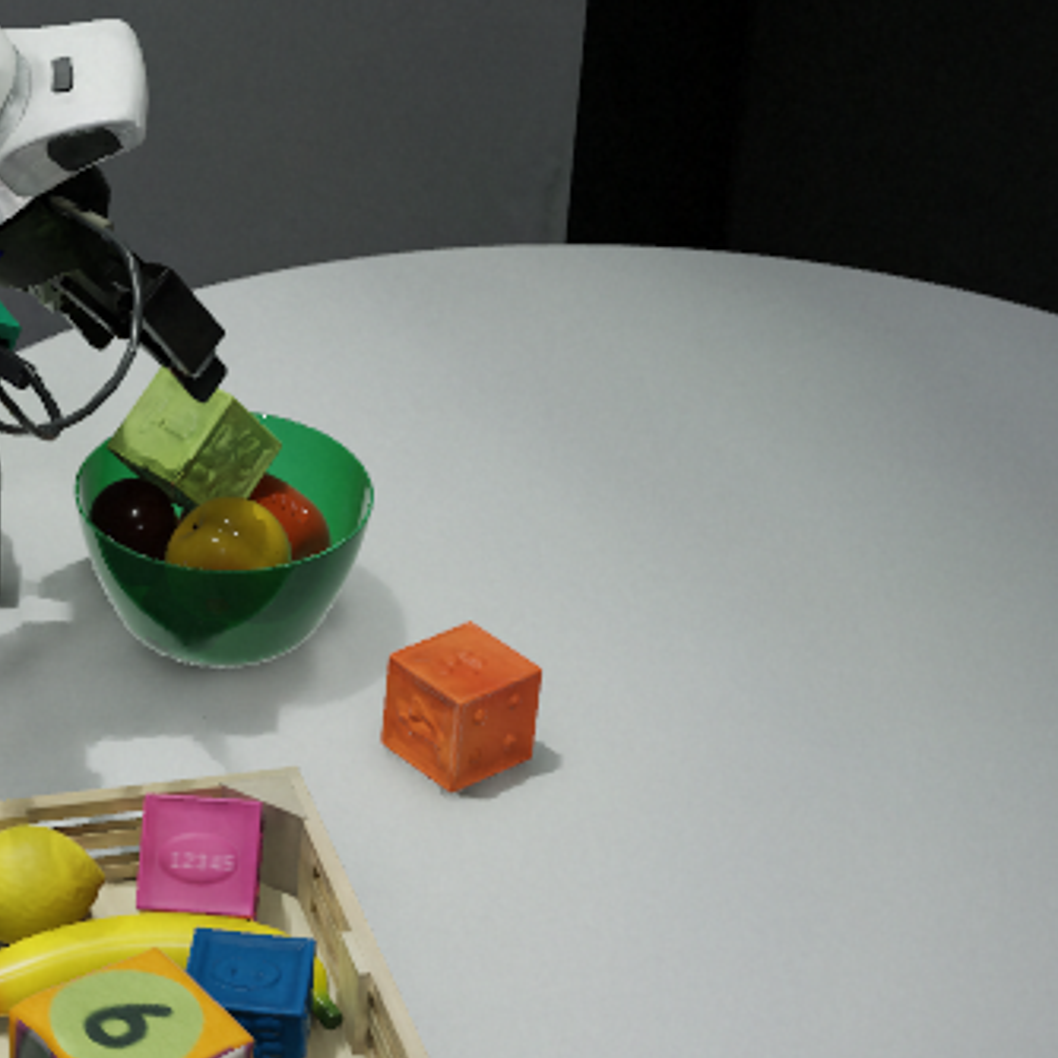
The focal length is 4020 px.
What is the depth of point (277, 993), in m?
1.766
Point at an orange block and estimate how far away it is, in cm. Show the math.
Pixel: (429, 717)
Edge pixels: (383, 699), (538, 713)
Apparent span = √((538 - 383)² + (713 - 699)²) = 156 px
True span ≈ 7.6 cm
Distance = focal length × true span / apparent span = 4020 × 7.6 / 156 = 195.8 cm
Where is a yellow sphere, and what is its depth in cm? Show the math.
Pixel: (239, 540)
Edge pixels: (174, 533), (285, 533)
Apparent span = 285 - 174 = 111 px
True span ≈ 5.6 cm
Distance = focal length × true span / apparent span = 4020 × 5.6 / 111 = 202.8 cm
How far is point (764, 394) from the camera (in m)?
2.284
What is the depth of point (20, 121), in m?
1.819
